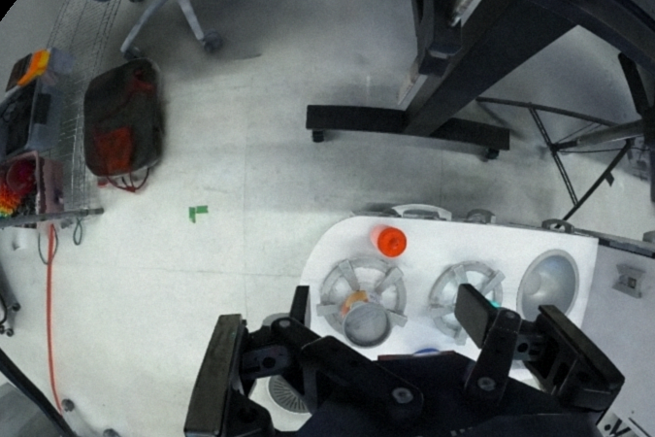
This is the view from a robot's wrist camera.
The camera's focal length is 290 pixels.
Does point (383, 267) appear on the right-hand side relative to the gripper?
yes
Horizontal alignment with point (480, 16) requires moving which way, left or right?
right
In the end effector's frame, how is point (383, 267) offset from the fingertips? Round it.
right: 2 inches, down: 3 inches, forward: 9 inches
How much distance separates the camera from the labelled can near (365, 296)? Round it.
about 15 inches
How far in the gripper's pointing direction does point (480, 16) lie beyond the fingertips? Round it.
about 5 inches
